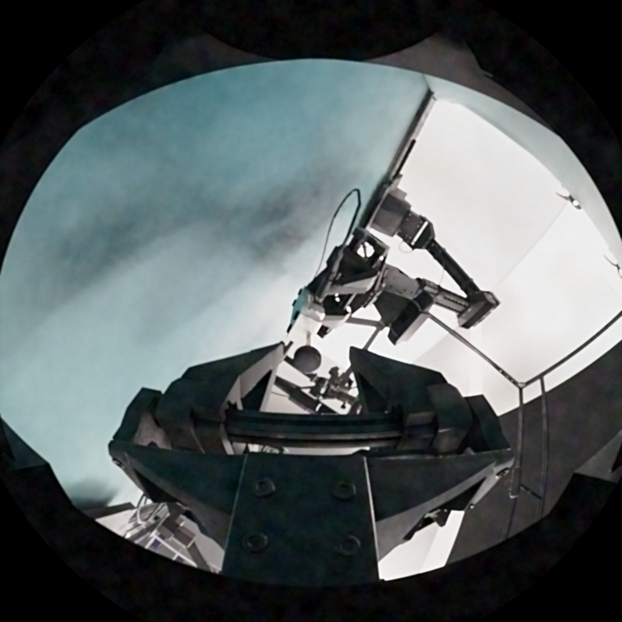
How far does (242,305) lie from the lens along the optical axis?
263mm

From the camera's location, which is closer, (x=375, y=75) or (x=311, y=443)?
(x=311, y=443)

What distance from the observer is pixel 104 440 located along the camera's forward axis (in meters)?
0.126

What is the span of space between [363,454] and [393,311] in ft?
0.948

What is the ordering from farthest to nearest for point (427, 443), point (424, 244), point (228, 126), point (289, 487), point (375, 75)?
point (424, 244), point (375, 75), point (228, 126), point (427, 443), point (289, 487)

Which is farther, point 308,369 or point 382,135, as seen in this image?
point 382,135

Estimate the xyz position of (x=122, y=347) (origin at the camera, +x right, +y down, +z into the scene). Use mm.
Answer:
(-115, 22, 116)

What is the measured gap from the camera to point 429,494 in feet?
0.140

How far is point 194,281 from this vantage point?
156mm

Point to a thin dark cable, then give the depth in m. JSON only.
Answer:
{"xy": [332, 265], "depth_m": 0.206}

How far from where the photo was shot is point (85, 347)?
0.284ft

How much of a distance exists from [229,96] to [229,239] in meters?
0.102

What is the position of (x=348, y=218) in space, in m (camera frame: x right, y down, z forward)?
(0.080, -0.197, 0.490)

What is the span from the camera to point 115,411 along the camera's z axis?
0.430 feet

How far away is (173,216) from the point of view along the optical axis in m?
0.104

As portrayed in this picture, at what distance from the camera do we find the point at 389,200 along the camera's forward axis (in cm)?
58.8

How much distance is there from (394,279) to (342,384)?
641 mm

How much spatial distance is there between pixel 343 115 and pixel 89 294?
245 mm
